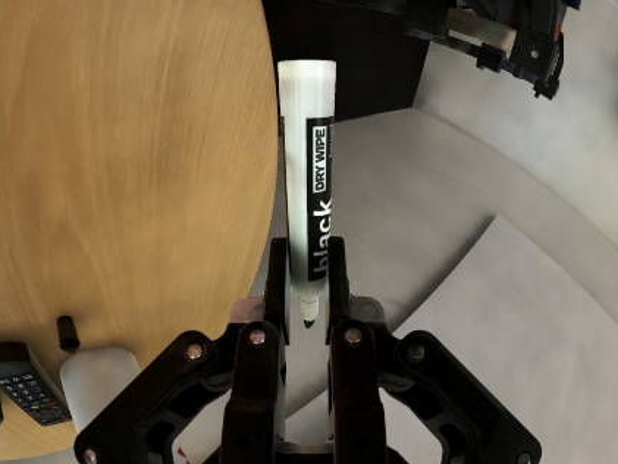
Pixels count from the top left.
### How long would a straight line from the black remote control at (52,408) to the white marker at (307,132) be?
Roughly 34.3 cm

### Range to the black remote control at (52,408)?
Roughly 16.3 cm

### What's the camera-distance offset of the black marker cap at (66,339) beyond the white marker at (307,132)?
Roughly 6.2 cm

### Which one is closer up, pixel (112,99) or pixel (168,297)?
Pixel (112,99)

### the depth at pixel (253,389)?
Roughly 6.5 cm

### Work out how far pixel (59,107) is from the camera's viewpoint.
Roughly 9.0 cm

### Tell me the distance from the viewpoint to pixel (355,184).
Roughly 89.7 cm

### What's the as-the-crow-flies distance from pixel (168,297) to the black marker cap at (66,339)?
Roughly 10.1 cm

